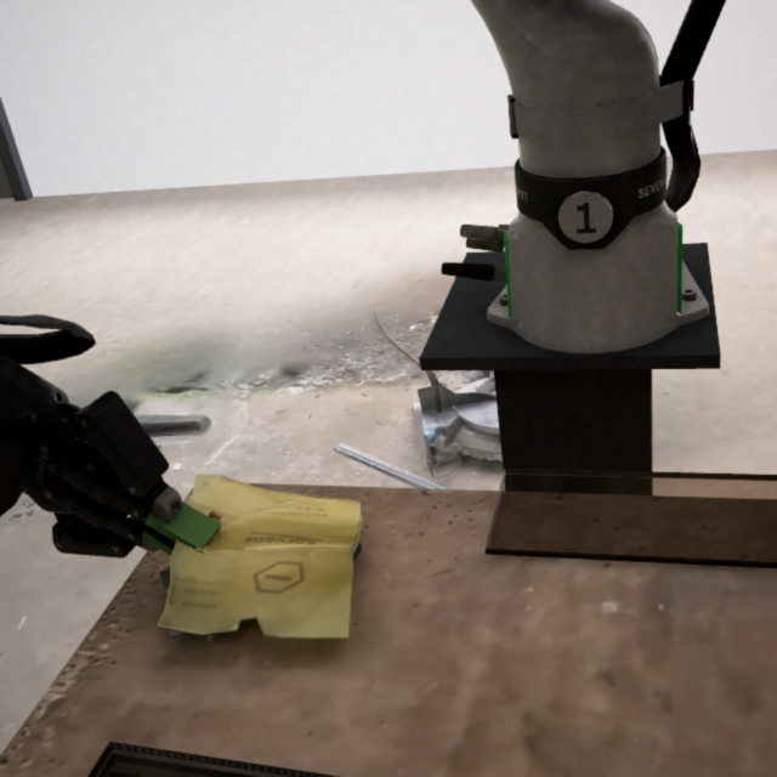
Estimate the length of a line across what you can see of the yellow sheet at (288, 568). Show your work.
True size ≈ 10.8 cm
Opposite edges: (173, 548), (351, 580)
Size in the image = √((351 − 173)² + (580 − 548)²) = 181 px
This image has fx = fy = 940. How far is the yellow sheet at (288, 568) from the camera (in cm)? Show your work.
Distance = focal length × true size / size in the image = 940 × 10.8 / 181 = 56.1 cm
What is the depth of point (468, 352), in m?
0.788
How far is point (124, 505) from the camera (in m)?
0.560
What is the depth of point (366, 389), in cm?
243.9
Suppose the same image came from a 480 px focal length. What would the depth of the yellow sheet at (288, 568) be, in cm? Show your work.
Distance = focal length × true size / size in the image = 480 × 10.8 / 181 = 28.6 cm
